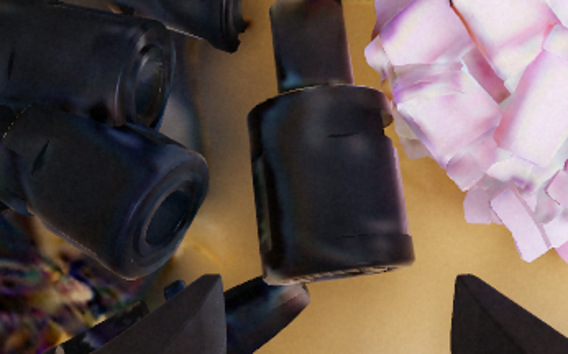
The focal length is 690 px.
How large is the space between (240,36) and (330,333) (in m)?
0.07

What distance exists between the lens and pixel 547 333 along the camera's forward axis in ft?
0.25

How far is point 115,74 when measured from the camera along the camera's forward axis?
0.420 ft

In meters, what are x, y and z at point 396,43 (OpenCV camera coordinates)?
(0.019, -0.023, 0.114)

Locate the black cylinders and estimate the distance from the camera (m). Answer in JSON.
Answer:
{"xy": [13, 141], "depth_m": 0.131}

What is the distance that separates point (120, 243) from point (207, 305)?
0.111 ft

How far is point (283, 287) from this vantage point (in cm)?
13.5

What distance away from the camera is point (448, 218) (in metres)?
0.13

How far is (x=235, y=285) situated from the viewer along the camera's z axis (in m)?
0.14

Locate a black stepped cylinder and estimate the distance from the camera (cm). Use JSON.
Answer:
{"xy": [345, 156], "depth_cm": 11.5}

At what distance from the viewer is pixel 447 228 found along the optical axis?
0.13 meters

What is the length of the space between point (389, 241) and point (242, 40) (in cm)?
6.0

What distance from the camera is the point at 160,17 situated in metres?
0.15

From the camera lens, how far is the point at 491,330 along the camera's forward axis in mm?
84

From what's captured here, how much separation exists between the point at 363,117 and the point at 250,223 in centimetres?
3.7

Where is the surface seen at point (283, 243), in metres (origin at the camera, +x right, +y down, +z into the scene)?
(0.000, 0.011, 0.115)
